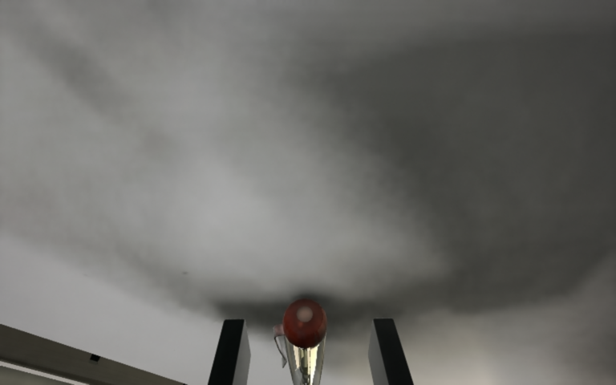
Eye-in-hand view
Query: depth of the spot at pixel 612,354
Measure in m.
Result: The camera is 0.153 m from the spot at pixel 612,354.
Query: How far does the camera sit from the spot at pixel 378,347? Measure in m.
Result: Around 0.101 m.
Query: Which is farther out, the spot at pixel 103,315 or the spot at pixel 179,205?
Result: It would be the spot at pixel 103,315.
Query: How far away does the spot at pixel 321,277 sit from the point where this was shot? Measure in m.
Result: Estimated at 0.104 m.
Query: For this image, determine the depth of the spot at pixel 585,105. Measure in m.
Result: 0.061 m.
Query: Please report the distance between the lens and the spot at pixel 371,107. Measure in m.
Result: Looks like 0.061 m.
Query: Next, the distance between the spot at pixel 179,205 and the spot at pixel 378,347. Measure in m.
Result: 0.076 m or so.
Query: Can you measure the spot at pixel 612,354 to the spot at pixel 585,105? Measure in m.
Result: Straight line: 0.164 m.
